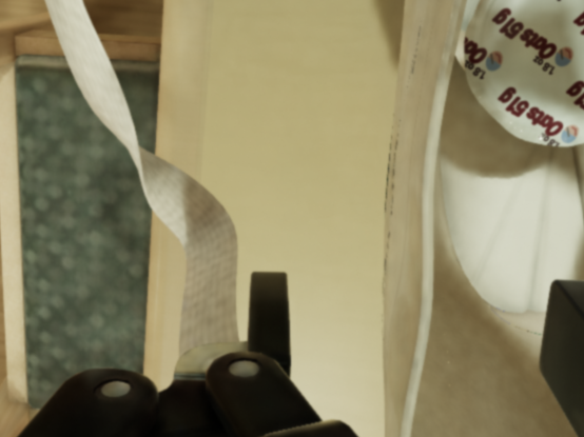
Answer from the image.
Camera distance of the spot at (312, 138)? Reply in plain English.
Relative to the camera, the spot at (312, 138) sits at a depth of 18.8 inches.
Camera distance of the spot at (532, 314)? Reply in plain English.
Relative to the camera, the spot at (532, 314) sits at a depth of 19.9 inches.
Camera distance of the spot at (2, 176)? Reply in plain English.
Relative to the camera, the spot at (2, 176) sits at a depth of 32.5 inches.
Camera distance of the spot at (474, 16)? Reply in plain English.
Relative to the camera, the spot at (474, 16) sits at a depth of 14.7 inches.
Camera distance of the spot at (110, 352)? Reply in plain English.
Relative to the camera, the spot at (110, 352) sits at a depth of 34.5 inches.
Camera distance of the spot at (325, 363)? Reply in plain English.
Relative to the camera, the spot at (325, 363) sits at a depth of 20.6 inches.
